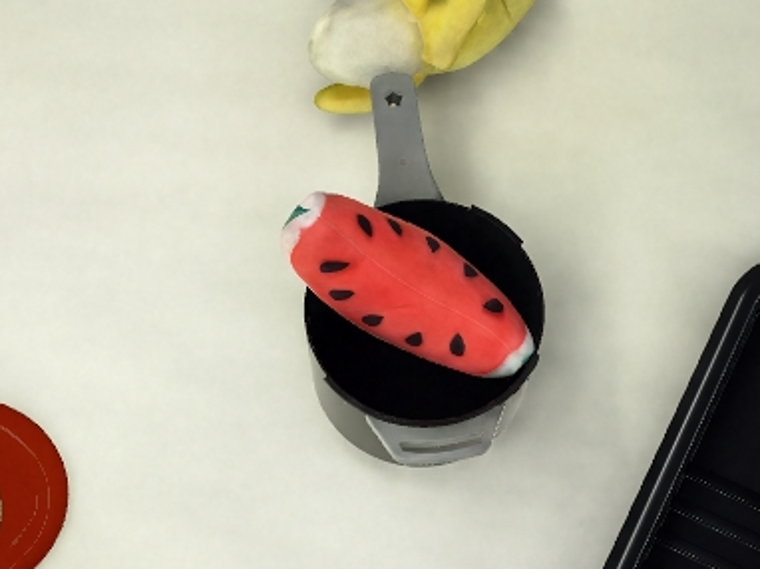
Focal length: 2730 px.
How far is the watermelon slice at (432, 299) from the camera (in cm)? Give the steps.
Real span ≈ 13.2 cm
Opposite edges: (284, 225), (533, 350)
Span in pixels = √((533 − 284)² + (350 − 225)²) = 279 px
Distance = focal length × real span / span in pixels = 2730 × 13.2 / 279 = 129.2 cm
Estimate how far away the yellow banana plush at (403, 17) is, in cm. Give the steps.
Real span ≈ 10.0 cm
Opposite edges: (322, 12), (515, 26)
Span in pixels = √((515 − 322)² + (26 − 12)²) = 194 px
Distance = focal length × real span / span in pixels = 2730 × 10.0 / 194 = 140.7 cm
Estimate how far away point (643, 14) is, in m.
1.407
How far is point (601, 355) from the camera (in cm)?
136.5
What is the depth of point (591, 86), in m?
1.398
